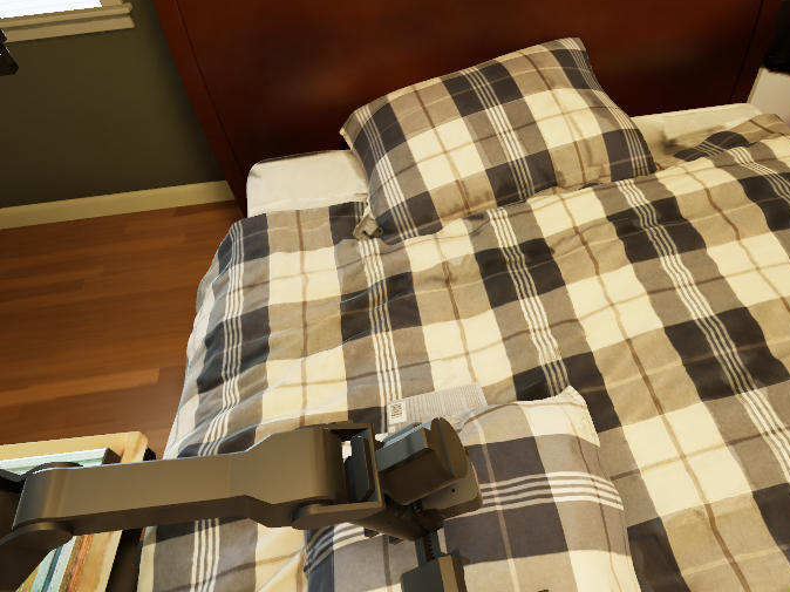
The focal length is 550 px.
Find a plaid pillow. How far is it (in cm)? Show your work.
Position in the image: (578, 136)
Edges: (363, 173), (615, 103)
Span in the image = √((615 − 363)² + (173 − 103)²) = 262 px
Actual span ≈ 66.1 cm
Distance = focal length × actual span / span in the image = 550 × 66.1 / 262 = 138.8 cm
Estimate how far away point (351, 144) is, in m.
1.513
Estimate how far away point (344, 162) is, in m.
1.500
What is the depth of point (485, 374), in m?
1.025
